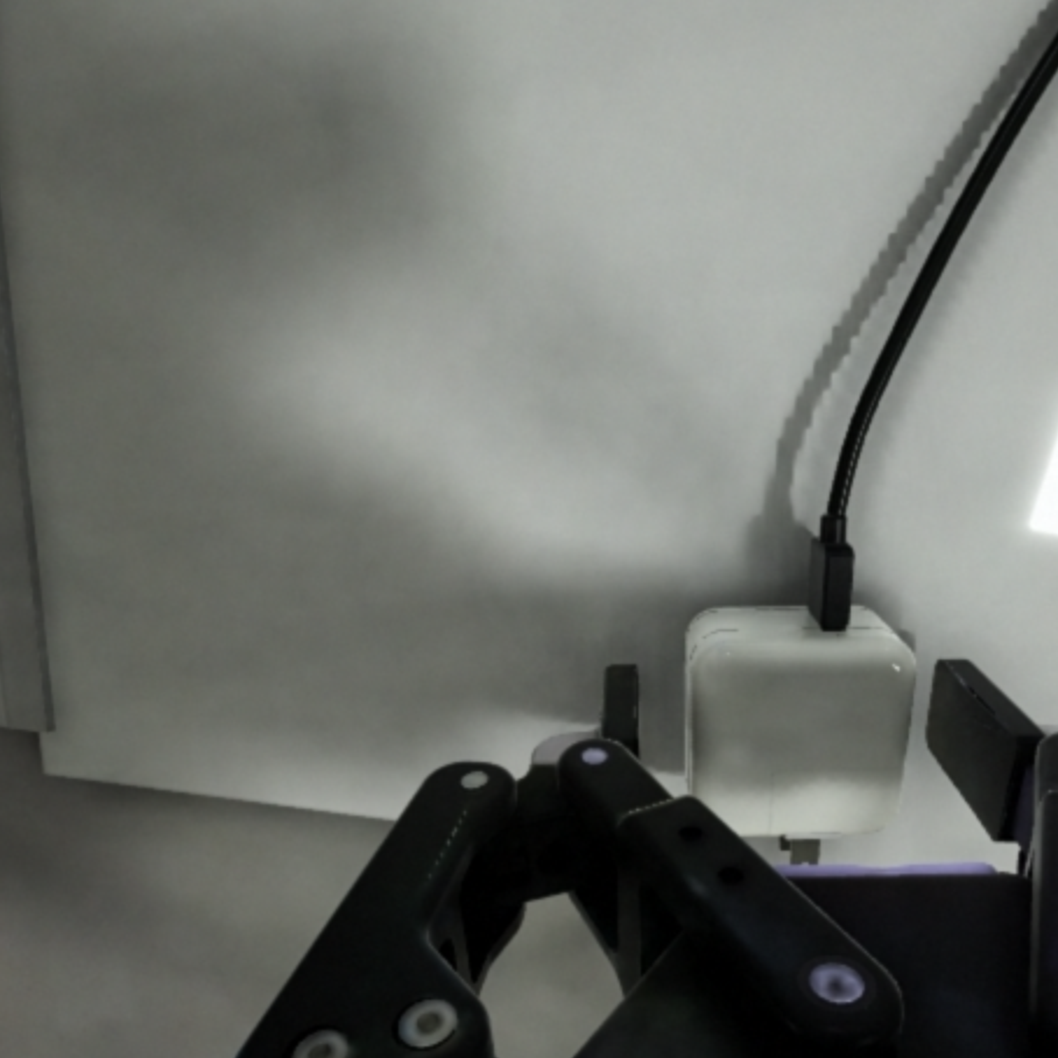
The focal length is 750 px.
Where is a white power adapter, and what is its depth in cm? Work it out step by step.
Pixel: (765, 767)
Edge pixels: (685, 735), (908, 735)
Span in pixels = 908 − 685 = 223 px
Physical span ≈ 4.5 cm
Depth = focal length × physical span ÷ span in pixels = 750 × 4.5 ÷ 223 = 15.1 cm
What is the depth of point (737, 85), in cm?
13.6
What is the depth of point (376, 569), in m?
0.17
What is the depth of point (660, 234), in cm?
14.4
